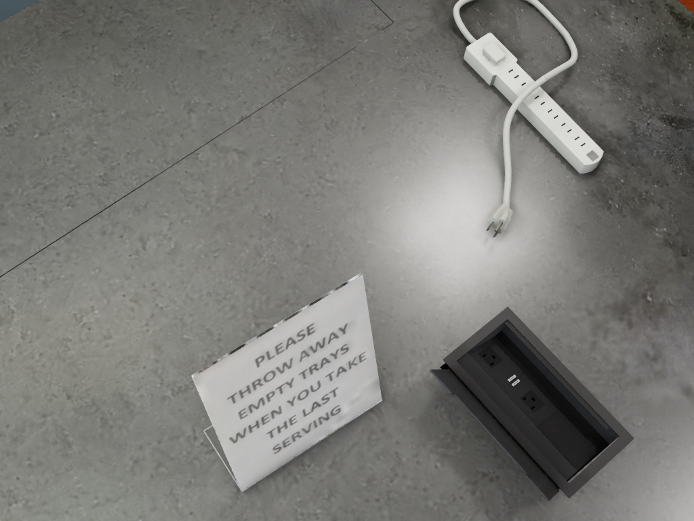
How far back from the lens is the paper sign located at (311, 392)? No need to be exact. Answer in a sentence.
The depth is 113 cm.

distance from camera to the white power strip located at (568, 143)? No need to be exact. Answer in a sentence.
That's 138 cm.

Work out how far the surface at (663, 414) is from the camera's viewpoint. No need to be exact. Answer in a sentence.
It's roughly 125 cm from the lens.

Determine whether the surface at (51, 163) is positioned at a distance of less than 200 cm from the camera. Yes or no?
yes

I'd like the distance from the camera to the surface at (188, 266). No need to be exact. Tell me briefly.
Estimated at 130 cm.

